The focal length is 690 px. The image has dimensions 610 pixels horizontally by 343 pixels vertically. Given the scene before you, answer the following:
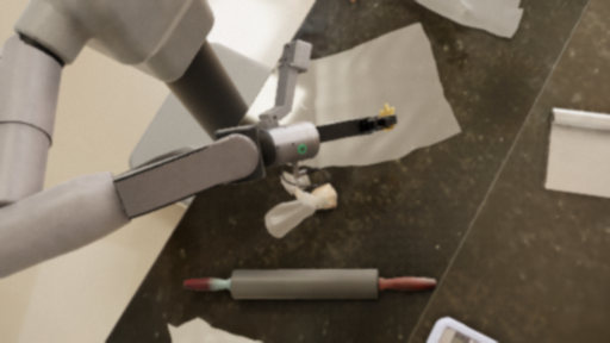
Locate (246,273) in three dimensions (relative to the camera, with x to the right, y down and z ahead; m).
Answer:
(-0.103, 0.178, 1.208)

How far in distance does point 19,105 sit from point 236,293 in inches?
18.79

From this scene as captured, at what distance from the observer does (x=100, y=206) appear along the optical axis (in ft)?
2.904

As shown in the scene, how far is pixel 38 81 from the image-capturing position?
39.20 inches

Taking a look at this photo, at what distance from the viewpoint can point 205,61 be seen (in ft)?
4.692

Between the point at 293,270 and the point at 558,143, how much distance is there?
1.590ft

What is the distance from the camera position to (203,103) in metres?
1.550

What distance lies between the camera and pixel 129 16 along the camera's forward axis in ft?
3.503

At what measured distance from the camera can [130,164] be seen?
2025 mm

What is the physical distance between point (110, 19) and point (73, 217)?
33.0cm

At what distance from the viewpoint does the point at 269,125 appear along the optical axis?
38.34 inches

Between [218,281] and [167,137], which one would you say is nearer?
[218,281]

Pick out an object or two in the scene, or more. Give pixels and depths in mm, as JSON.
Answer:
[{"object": "small knotted bag", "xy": [304, 209], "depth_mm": 1253}, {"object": "grey rolling pin", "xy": [353, 279], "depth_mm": 1170}]

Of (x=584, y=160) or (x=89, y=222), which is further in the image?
(x=584, y=160)

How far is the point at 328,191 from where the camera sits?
4.123 ft

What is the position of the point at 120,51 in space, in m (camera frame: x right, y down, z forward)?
(-0.300, -0.195, 1.124)

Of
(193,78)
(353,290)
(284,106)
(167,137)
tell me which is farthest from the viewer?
(167,137)

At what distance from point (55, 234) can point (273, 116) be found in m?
0.329
